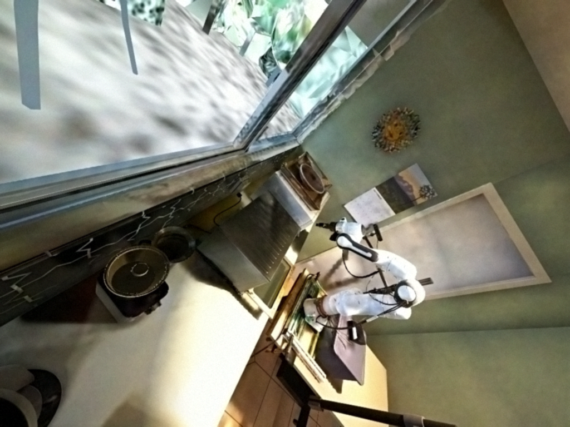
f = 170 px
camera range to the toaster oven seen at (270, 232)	0.8 m
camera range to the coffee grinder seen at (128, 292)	0.4 m
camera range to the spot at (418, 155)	1.2 m
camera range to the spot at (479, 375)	1.4 m
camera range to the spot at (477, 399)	1.3 m
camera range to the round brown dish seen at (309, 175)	1.3 m
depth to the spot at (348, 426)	1.0 m
